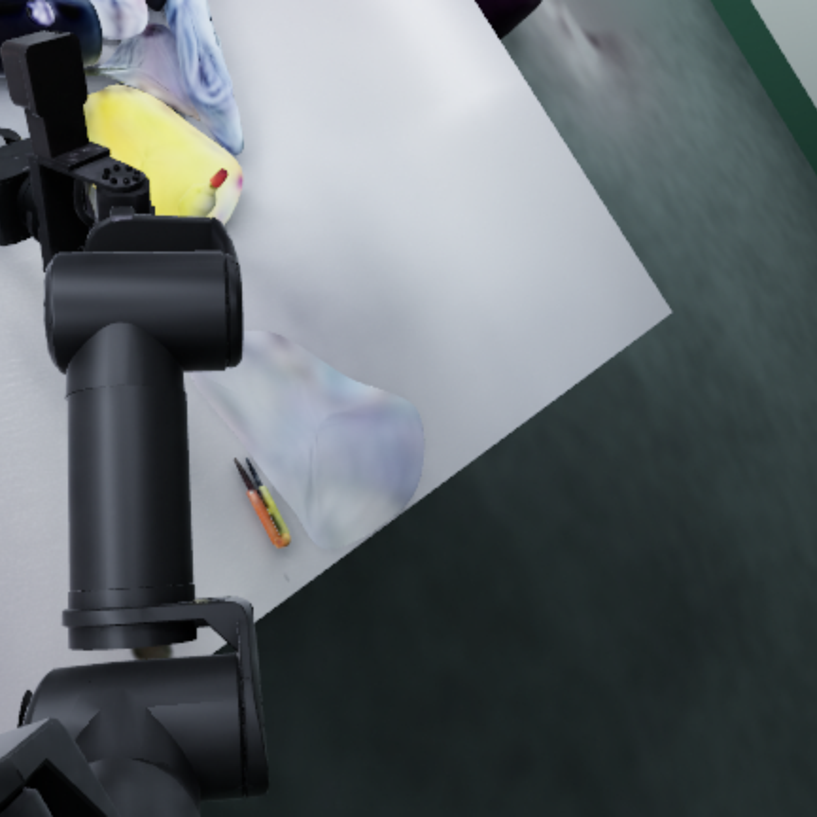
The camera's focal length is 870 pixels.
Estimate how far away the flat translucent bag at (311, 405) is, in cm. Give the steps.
Physical size ≈ 27.0 cm
Opposite edges: (256, 331), (394, 515)
Apparent size = √((394 − 256)² + (515 − 331)²) = 230 px
Distance from the camera = focal length × physical size / apparent size = 870 × 27.0 / 230 = 102.1 cm
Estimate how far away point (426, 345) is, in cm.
116.2
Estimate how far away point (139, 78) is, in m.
1.03
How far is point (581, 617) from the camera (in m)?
2.25
